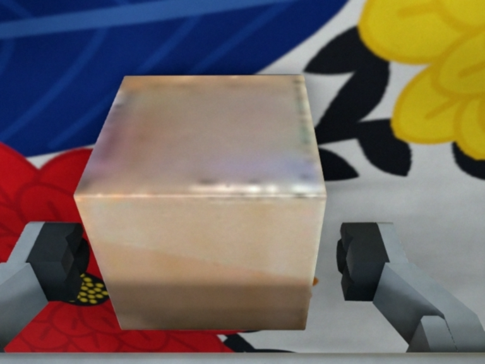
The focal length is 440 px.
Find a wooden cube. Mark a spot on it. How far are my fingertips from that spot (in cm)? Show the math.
Where the fingertips would meet: at (212, 233), depth ≈ 13.8 cm
Wooden cube: at (163, 196), depth ≈ 10.2 cm
Forward = object depth − fingertip depth = 10.2 − 13.8 = -3.6 cm
Right of the fingertips ≈ -0.9 cm
Down from the fingertips ≈ -1.3 cm
Distance = √(forward² + right² + down²) = √((-3.6)² + (-0.9)² + (-1.3)²) = 3.9 cm
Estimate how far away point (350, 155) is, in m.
0.169
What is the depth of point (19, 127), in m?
0.161
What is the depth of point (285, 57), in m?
0.144
